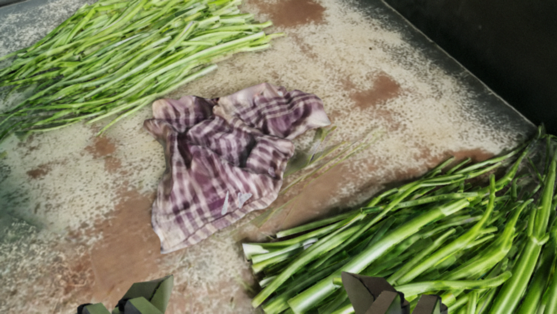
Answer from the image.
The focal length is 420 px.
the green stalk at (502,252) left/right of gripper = right
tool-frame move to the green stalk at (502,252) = right by 218 mm, down by 25 mm, forward by 125 mm
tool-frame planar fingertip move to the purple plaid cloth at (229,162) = left by 24 mm, up by 49 mm
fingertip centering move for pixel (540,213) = right by 272 mm, up by 4 mm
